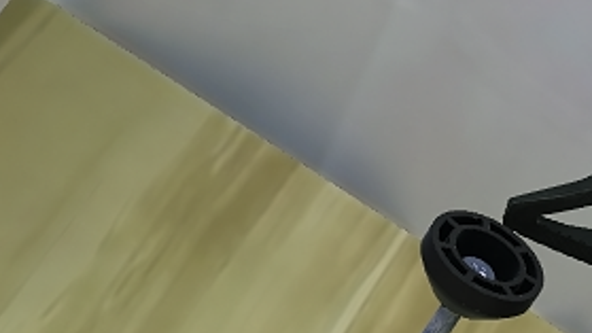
Give me the range from the camera to point x=109, y=191.
Answer:
2.15 metres
From the camera's point of view, is point x=361, y=308 more than 1 metre away? Answer yes or no.
Answer:
Yes
I need the actual distance from point x=361, y=308 to point x=419, y=272, not the on-screen one.
Answer:
0.07 metres
